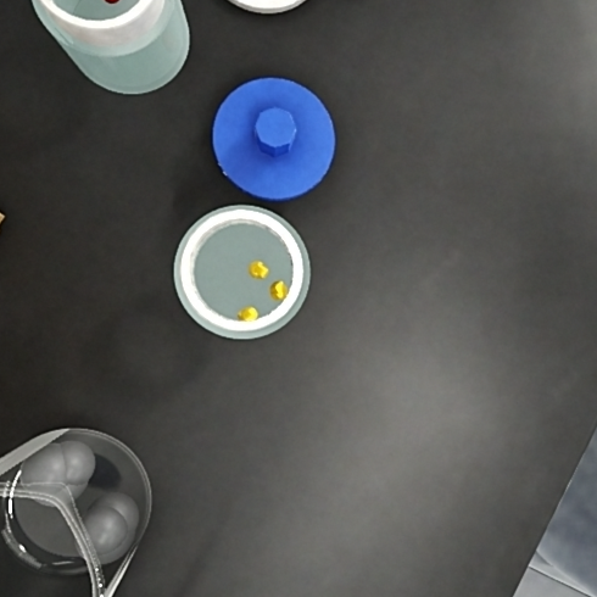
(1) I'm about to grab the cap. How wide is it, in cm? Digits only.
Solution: 5.5
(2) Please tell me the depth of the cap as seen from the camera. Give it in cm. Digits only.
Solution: 25.1
